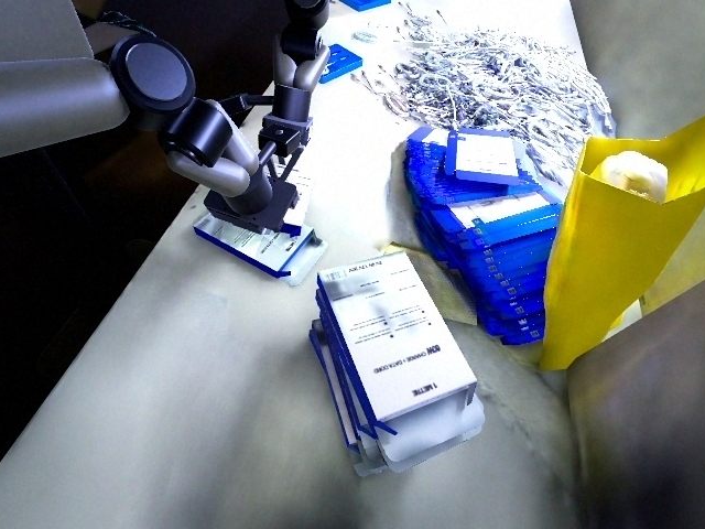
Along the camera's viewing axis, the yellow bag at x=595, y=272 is forty-three centimetres out.
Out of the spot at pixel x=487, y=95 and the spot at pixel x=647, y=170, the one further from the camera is the spot at pixel x=487, y=95.
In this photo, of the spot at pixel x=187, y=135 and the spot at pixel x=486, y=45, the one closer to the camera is the spot at pixel x=187, y=135.
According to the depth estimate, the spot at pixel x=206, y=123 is thirty-six centimetres from the camera.
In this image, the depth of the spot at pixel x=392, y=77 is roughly ninety-two centimetres.
